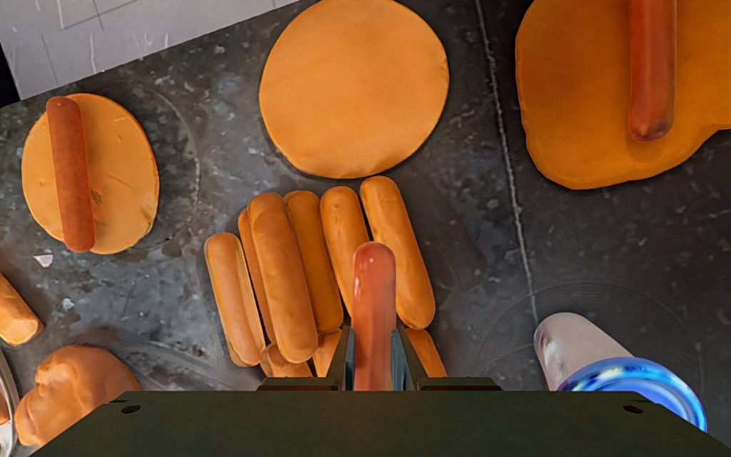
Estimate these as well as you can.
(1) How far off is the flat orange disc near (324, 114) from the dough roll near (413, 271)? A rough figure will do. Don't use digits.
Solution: fourteen centimetres
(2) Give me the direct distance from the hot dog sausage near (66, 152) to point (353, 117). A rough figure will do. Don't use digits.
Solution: twenty-five centimetres
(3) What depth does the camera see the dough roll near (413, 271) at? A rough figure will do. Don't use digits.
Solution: twenty-seven centimetres
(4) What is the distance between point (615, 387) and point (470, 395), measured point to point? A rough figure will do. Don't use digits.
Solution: fourteen centimetres
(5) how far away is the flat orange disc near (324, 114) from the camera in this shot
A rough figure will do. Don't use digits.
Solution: twenty-eight centimetres
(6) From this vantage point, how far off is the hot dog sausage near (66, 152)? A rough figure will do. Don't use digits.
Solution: thirty centimetres
